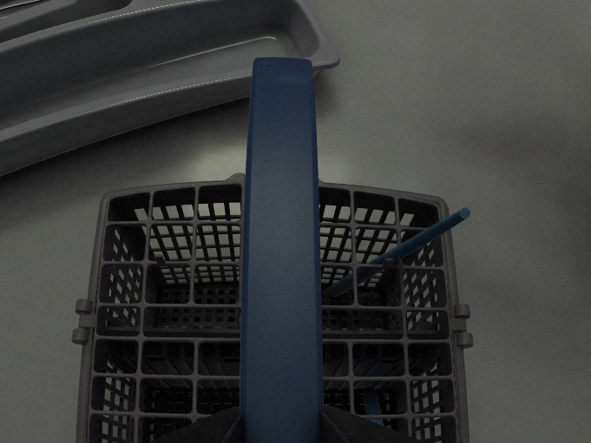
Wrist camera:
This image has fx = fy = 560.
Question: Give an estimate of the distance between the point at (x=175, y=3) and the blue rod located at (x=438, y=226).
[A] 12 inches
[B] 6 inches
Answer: [A] 12 inches

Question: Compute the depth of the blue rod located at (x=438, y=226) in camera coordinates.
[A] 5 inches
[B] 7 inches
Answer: [B] 7 inches

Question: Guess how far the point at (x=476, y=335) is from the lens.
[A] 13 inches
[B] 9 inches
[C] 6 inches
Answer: [A] 13 inches

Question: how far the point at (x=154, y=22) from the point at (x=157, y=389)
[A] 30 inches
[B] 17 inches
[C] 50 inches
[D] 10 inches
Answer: [D] 10 inches

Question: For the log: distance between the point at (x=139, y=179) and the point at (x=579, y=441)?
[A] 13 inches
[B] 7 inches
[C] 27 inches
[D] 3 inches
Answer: [A] 13 inches

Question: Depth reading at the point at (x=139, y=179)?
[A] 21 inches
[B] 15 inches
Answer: [B] 15 inches

